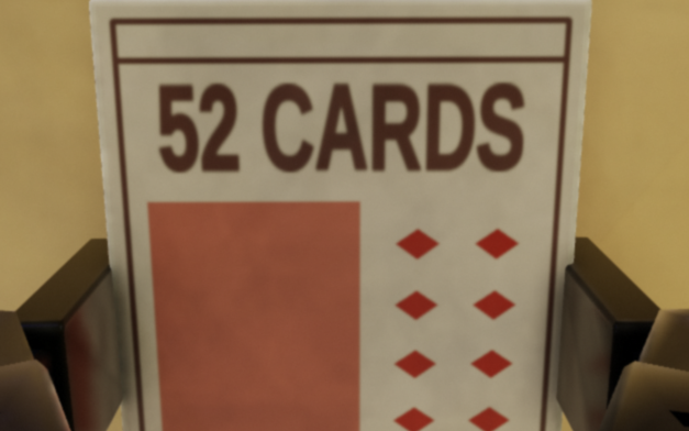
In the real scene, the surface at (195, 399) and the surface at (254, 408) are separated by 0.01 m, point to point.
From where the picture was taken, the surface at (217, 66) is about 0.10 m away.
In camera coordinates, the surface at (254, 408) has a depth of 0.12 m.
From the viewpoint of this photo, the surface at (386, 306) is 0.11 m away.
The actual distance between the surface at (251, 118) and the surface at (299, 67) is close to 0.01 m.
The surface at (217, 66) and the surface at (386, 306) are 0.04 m apart.
The distance between the lens and the surface at (195, 399) is 0.12 m.
